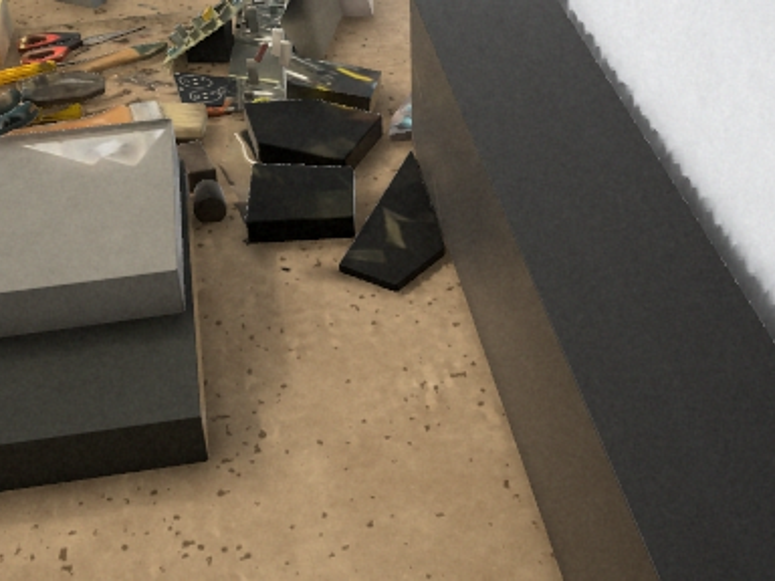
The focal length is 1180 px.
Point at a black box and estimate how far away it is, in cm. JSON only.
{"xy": [279, 186], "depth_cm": 97.6}
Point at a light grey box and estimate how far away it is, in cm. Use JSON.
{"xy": [65, 233], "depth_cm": 82.7}
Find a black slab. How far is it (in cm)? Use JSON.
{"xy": [414, 245], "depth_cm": 93.8}
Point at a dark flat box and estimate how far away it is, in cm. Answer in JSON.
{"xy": [3, 396], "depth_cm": 75.5}
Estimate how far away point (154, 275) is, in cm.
79.5
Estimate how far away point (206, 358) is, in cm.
84.7
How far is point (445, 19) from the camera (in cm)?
93.2
